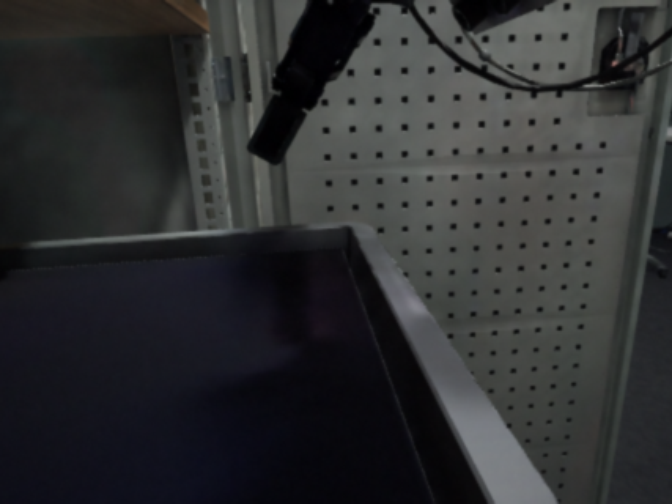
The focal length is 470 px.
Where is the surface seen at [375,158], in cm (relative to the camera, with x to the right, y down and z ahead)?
(5.9, -13.8, 68.8)

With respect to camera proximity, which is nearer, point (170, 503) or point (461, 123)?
point (170, 503)

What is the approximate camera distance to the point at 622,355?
817mm

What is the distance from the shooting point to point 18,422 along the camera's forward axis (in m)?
0.158

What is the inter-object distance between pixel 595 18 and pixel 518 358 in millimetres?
539

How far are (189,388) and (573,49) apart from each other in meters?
0.708

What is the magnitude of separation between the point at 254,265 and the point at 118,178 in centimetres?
50.5

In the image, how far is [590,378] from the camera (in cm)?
82.4

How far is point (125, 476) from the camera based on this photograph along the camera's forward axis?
0.132 metres

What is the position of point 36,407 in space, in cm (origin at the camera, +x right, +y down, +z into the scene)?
(-10.4, 5.4, 16.6)

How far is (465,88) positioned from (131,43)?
472 millimetres

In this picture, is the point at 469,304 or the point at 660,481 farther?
the point at 660,481

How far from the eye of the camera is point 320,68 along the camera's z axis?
24.1cm

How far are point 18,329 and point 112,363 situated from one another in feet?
0.230

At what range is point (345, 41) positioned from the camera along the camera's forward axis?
0.233 m

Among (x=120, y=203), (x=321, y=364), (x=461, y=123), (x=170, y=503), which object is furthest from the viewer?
(x=120, y=203)

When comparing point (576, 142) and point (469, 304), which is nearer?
point (576, 142)

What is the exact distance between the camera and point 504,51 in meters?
0.651

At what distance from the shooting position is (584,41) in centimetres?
65.3

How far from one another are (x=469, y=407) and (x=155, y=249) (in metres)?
0.259

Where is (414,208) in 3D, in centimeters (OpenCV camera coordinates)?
(12.1, -6.6, 71.4)

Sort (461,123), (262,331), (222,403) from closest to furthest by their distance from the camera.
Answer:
(222,403) < (262,331) < (461,123)

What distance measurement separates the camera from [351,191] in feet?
2.302
